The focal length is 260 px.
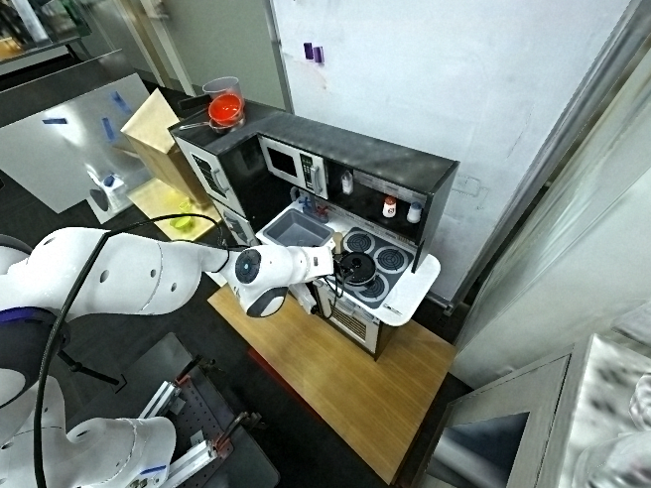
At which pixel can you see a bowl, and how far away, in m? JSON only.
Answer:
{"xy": [229, 104], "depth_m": 0.879}

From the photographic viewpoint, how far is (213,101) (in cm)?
84.8

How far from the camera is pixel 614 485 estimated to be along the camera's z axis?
1.086 feet

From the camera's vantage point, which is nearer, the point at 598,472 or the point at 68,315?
the point at 68,315

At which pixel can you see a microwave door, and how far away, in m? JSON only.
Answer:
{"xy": [298, 171], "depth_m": 0.819}

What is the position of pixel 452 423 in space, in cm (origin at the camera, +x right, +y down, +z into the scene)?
(51.5, 73.4, 107.7)

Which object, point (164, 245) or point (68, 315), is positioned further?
point (164, 245)

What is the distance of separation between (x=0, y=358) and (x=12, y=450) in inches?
12.49

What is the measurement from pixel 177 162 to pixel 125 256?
1168mm

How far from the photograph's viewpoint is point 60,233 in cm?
28.0

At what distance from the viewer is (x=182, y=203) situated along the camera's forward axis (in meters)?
1.461

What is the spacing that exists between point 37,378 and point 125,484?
0.532 meters

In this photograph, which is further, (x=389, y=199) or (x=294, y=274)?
(x=389, y=199)

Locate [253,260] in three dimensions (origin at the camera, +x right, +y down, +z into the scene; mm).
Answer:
(-141, 30, 487)

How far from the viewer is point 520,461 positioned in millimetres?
501

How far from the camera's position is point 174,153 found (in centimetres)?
123.3

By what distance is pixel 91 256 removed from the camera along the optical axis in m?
0.258

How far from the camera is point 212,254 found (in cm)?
52.0

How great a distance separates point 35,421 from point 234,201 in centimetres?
78.5
